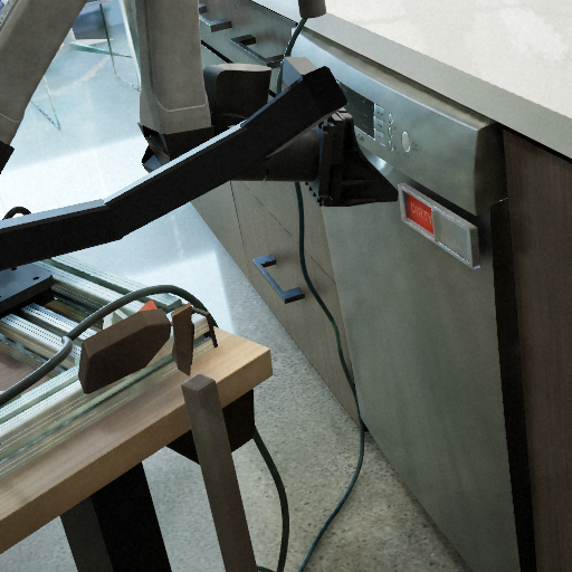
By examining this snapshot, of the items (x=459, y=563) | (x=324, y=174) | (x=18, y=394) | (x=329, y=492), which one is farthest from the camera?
(x=329, y=492)

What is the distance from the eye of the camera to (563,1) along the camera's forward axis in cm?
120.3

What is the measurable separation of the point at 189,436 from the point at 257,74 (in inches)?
15.10

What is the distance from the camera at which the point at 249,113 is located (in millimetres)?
1058

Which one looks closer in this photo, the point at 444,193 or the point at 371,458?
the point at 444,193

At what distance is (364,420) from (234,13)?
78.6 cm

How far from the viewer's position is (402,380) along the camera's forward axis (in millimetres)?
1501

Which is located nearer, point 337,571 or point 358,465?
point 337,571

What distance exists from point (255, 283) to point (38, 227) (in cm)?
188.8

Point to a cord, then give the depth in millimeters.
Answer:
(67, 349), 815 millimeters

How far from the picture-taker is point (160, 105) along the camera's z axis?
1.007 meters

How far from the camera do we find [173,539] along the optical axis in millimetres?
1802

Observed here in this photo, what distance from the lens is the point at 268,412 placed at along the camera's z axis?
82.78 inches

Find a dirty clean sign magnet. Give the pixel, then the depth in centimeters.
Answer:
(444, 220), 113.4 centimeters

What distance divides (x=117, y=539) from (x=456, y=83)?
601 millimetres

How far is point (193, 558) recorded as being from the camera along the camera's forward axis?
174.9 cm

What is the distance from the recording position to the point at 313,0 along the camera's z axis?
0.519 m

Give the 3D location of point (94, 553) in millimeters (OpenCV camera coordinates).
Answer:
(-212, 297, 1136)

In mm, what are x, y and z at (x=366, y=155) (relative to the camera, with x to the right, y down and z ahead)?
(107, -171, 1350)
